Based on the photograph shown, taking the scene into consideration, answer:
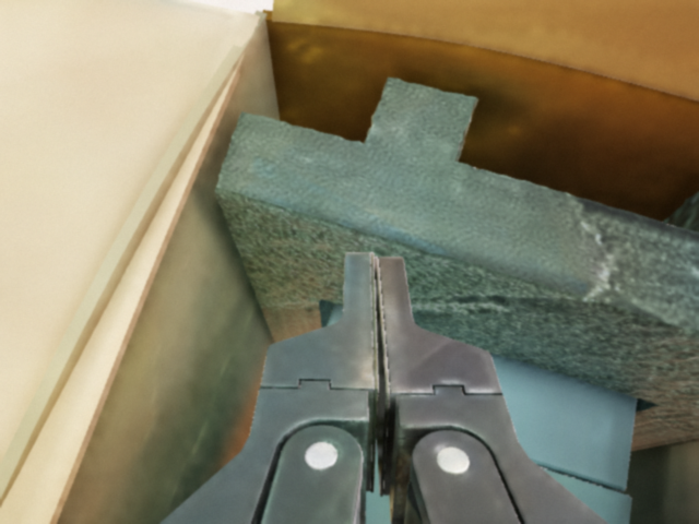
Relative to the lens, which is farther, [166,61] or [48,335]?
[166,61]

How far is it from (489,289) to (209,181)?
5.01 inches

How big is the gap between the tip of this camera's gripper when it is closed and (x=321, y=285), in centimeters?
18.6

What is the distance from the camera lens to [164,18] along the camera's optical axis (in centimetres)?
25.4

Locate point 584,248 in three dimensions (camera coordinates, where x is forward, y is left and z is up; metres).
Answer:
(0.231, -0.090, 0.005)

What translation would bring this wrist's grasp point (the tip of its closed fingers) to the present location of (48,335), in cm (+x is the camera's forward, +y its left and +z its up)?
(8.6, 10.8, -1.9)

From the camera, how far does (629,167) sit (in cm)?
28.4

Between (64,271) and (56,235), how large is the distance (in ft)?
0.048

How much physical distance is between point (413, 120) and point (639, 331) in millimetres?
123

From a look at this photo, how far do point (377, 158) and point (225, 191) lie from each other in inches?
2.46

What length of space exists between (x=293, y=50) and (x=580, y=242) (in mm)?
148

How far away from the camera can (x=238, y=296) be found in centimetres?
35.4

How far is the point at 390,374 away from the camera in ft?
0.280

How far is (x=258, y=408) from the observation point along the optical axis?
0.078 metres

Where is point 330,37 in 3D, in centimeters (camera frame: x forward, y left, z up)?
(25.9, 0.8, 9.7)

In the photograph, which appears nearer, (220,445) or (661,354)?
(661,354)

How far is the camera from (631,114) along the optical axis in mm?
254

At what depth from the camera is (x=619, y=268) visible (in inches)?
9.00

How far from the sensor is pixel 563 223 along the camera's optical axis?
0.235 meters

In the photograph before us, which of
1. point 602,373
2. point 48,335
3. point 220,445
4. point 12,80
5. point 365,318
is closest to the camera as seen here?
point 365,318

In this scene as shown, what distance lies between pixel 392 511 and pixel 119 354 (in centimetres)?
15.0

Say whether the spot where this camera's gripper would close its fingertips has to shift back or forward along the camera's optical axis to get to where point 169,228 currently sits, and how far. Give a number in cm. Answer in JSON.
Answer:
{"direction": "forward", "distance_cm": 10.6}

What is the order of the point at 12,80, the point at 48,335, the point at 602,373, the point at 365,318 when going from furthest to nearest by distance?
1. the point at 602,373
2. the point at 12,80
3. the point at 48,335
4. the point at 365,318

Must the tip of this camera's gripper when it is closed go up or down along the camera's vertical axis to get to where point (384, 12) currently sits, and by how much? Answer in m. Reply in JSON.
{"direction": "up", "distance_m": 0.106}

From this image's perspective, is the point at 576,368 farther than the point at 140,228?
Yes

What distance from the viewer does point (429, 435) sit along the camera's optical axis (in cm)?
7.6

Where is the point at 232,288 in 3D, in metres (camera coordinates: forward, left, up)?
(0.338, 0.066, -0.015)
